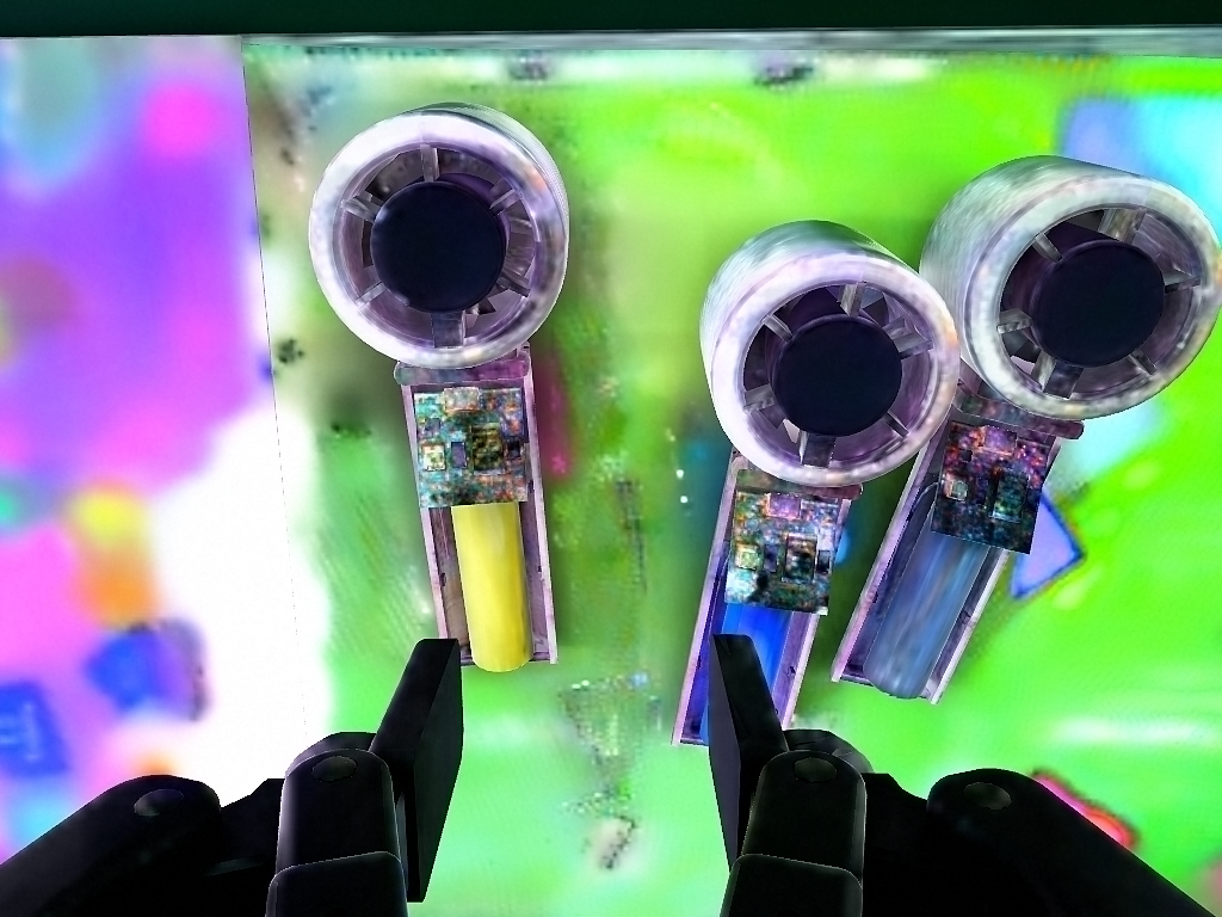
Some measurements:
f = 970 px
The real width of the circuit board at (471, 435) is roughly 2.8 cm.
